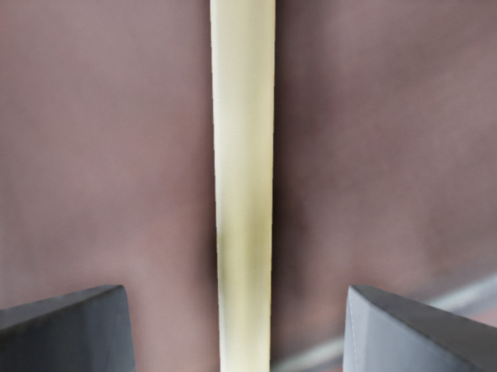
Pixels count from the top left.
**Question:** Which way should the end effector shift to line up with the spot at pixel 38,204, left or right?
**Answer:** left

